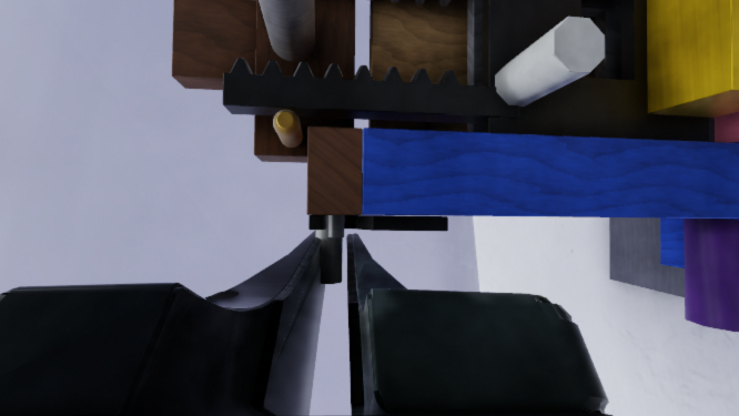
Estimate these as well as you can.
[request] What distance is the blue post near (506, 170) from the camera at in cm? A rough figure will do. Tell me briefly.
[reply] The depth is 11 cm.
[request] I wonder if the purple-handled rod near (715, 274) is further away from the camera than the spot at pixel (255, 306).
[reply] yes
[request] Does the spot at pixel (724, 369) or the spot at pixel (283, 38) sit farther from the camera? Tell me briefly.
[reply] Looks like the spot at pixel (724, 369).
[request] Which is further into the scene, the spot at pixel (346, 190) or the spot at pixel (640, 346)? Tell me briefly.
[reply] The spot at pixel (640, 346).
[request] How far off is the spot at pixel (192, 59) from whoever took this picture in cm? A rough figure will do. Tell me briefly.
[reply] That's 12 cm.
[request] Find the real distance, not the image one, between the purple-handled rod near (715, 274) and the blue post near (506, 170). Answer in cm. A rough figure will do. Tell me briefly.
[reply] approx 9 cm
